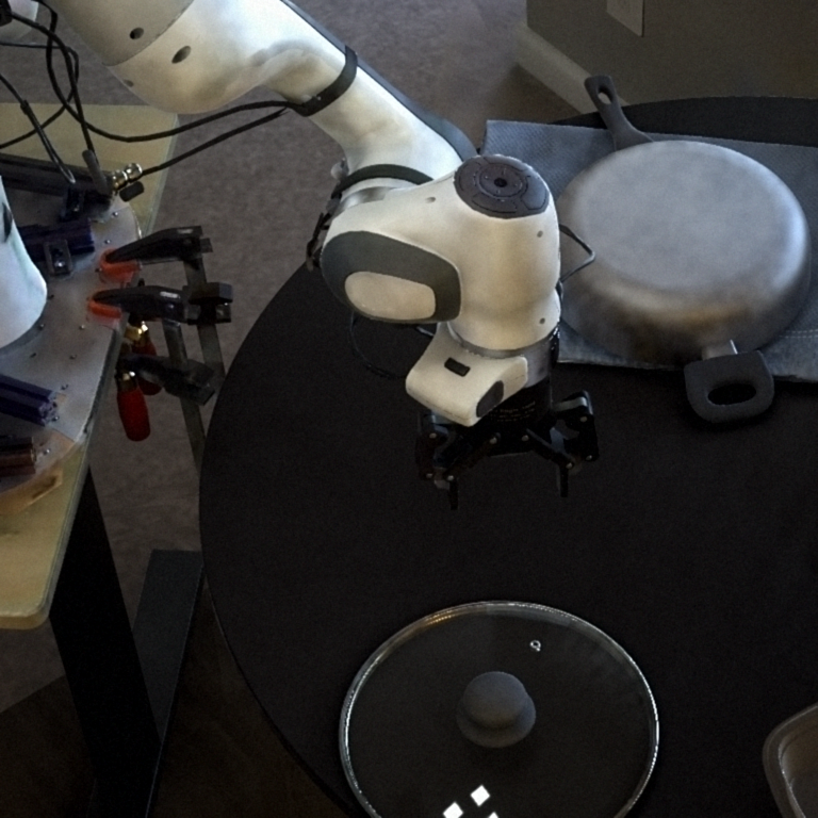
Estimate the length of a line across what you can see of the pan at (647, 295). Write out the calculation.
Actual span ≈ 26.0 cm
Edge pixels: (562, 192), (789, 324)
Span in the image = sqrt((789 - 562)^2 + (324 - 192)^2) = 263 px
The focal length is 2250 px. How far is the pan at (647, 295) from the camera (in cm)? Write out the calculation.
Distance = focal length * actual span / span in the image = 2250 * 26.0 / 263 = 222.4 cm
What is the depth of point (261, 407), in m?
2.19
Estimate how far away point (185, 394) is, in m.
2.21
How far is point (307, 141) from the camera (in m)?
3.58
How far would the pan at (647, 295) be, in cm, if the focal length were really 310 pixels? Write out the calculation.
Distance = focal length * actual span / span in the image = 310 * 26.0 / 263 = 30.6 cm
